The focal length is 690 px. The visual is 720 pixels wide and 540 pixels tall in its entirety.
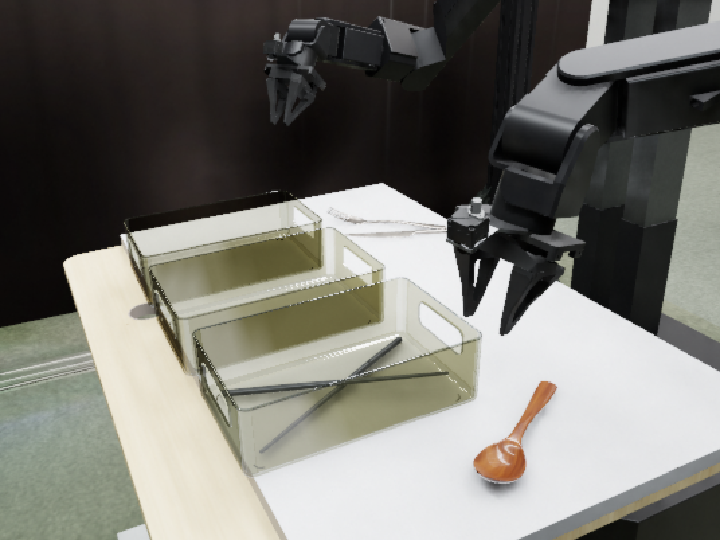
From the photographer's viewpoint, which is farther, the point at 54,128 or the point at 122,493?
the point at 54,128

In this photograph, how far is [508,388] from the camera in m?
0.749

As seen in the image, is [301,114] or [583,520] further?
[301,114]

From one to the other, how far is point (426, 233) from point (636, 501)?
1.835 feet

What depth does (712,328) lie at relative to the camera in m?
2.087

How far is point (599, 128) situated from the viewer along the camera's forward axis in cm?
61.1

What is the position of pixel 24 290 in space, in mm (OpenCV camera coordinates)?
(-1016, 64, 2043)

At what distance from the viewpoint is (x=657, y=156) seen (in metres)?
1.157

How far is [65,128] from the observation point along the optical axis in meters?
1.913

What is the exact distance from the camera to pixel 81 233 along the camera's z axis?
205.5 centimetres

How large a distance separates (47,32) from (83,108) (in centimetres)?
23.2

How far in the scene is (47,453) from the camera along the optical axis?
1.572 metres

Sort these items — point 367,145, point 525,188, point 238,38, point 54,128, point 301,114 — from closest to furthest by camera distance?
point 525,188 → point 54,128 → point 238,38 → point 301,114 → point 367,145

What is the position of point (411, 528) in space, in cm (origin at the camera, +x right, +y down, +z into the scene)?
(4.1, 20.8, 57.9)

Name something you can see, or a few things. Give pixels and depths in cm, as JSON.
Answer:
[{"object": "smoky clear plastic bin", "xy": [259, 435], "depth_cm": 60.7}, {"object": "brown wooden spoon", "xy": [490, 466], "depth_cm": 63.6}]

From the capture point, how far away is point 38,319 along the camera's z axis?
209.5cm

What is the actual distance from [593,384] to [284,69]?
0.773 m

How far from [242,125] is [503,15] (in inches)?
34.31
